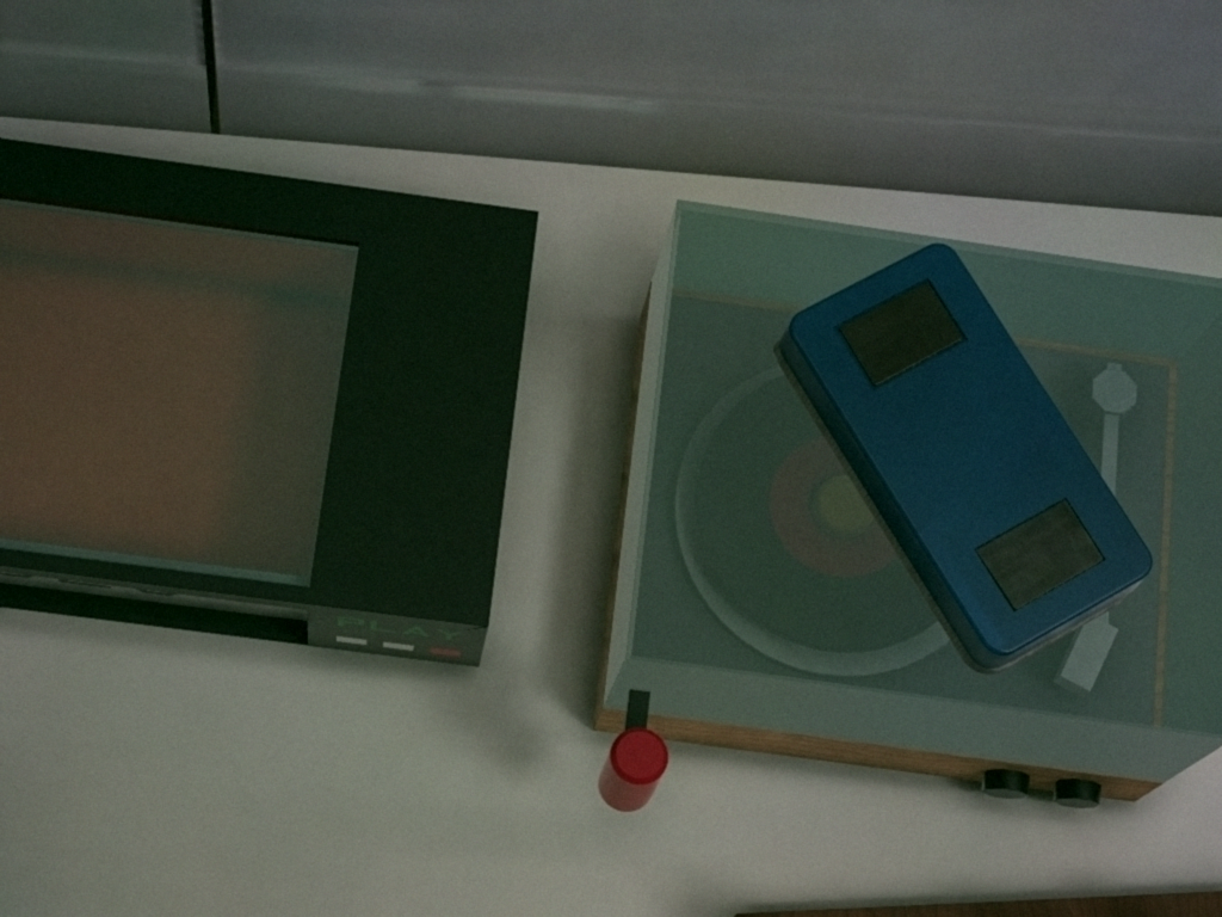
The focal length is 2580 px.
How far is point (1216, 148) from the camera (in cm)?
86.6
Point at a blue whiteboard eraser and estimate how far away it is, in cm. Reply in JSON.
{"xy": [925, 473], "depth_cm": 69.1}
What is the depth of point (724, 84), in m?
0.831
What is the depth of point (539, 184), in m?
0.835
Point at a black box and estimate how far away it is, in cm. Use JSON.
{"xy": [198, 326], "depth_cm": 75.8}
